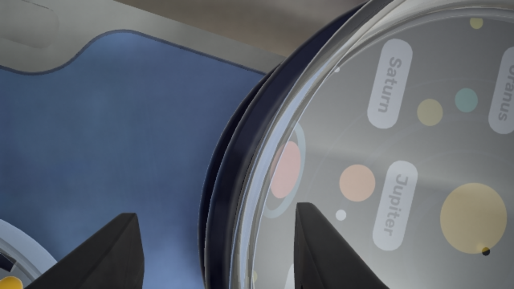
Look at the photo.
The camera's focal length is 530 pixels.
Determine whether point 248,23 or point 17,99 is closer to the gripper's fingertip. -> Point 17,99 — that one's closer.
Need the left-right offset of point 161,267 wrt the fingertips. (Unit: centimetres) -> Maybe 2.7 centimetres to the left.
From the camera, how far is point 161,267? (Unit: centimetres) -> Estimated at 19.0 centimetres.
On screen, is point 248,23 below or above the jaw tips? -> In the photo, point 248,23 is above the jaw tips.
